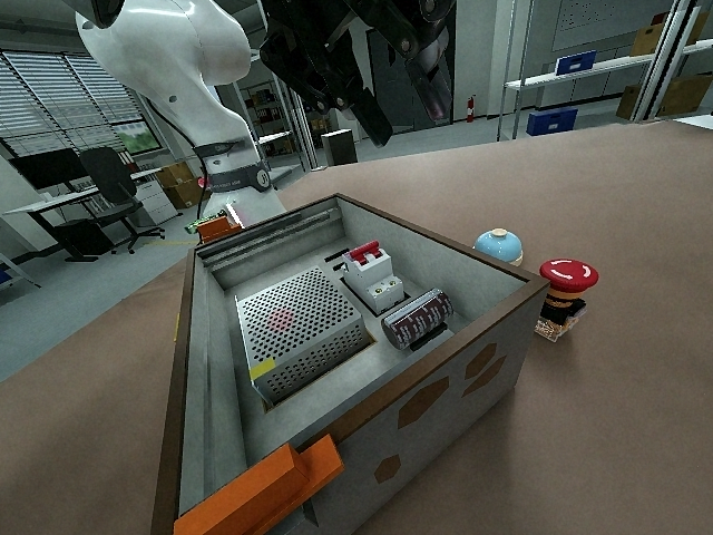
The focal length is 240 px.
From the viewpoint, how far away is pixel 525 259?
34.5 centimetres

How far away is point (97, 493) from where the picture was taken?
211 mm

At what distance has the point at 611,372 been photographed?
0.679 feet

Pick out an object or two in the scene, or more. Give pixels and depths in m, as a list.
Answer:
- silver metal box [283,360]: 0.187 m
- electrolytic capacitor [413,326]: 0.197 m

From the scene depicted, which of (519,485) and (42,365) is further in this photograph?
(42,365)

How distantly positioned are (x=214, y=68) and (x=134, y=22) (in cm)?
11.2

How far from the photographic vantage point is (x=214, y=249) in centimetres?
30.7

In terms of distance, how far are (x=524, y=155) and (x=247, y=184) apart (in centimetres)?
77.5

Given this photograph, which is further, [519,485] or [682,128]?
[682,128]

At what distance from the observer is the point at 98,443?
0.248m

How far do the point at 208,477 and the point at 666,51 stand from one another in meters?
1.244

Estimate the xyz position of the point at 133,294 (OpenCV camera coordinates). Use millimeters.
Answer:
(-464, 57, 495)

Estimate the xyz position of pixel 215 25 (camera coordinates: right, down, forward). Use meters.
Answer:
(-0.235, -0.403, 0.397)

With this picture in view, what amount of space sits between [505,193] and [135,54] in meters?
0.680

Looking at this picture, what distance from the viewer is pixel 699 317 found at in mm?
230

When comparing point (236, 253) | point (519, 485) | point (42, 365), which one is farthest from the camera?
point (42, 365)

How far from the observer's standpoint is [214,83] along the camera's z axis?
1.459ft

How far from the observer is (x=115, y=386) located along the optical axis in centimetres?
30.6
